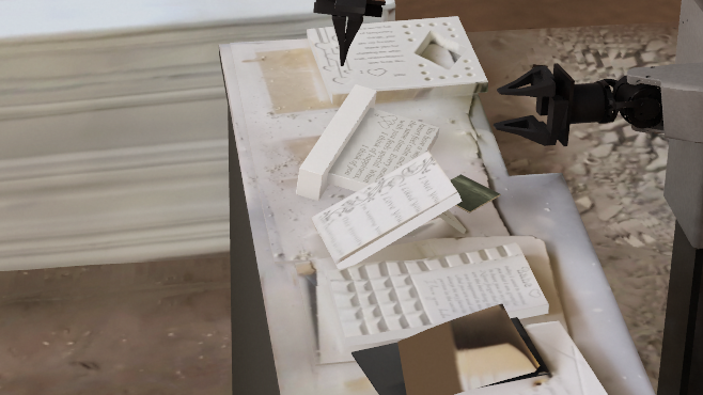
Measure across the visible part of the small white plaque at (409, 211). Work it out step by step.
Physical span ≈ 19.2 cm
Opposite edges: (330, 255), (453, 187)
Apparent span = √((453 - 330)² + (255 - 187)²) = 141 px
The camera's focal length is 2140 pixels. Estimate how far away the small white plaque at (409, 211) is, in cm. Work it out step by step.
Distance = focal length × physical span / apparent span = 2140 × 19.2 / 141 = 291.4 cm
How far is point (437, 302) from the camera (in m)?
2.833
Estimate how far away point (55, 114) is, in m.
4.331
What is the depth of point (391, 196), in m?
2.973
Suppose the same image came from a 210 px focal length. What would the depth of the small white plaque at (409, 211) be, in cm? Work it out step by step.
Distance = focal length × physical span / apparent span = 210 × 19.2 / 141 = 28.6 cm
